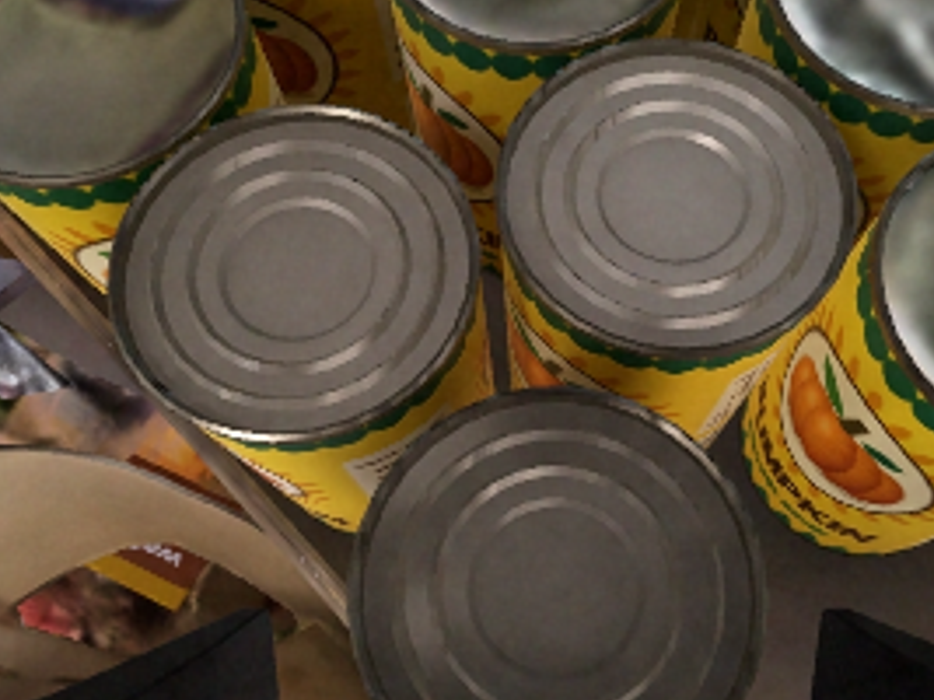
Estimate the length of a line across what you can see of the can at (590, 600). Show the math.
Actual size ≈ 5.4 cm
Edge pixels: (347, 600), (768, 600)
Apparent size = 768 - 347 = 421 px
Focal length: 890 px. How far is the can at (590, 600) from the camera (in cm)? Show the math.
Depth = focal length × actual size / apparent size = 890 × 5.4 / 421 = 11.4 cm
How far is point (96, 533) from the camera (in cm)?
52.9
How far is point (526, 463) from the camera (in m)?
0.122
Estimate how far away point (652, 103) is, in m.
0.140
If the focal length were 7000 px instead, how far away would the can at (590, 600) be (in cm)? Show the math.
Depth = focal length × actual size / apparent size = 7000 × 5.4 / 421 = 89.8 cm
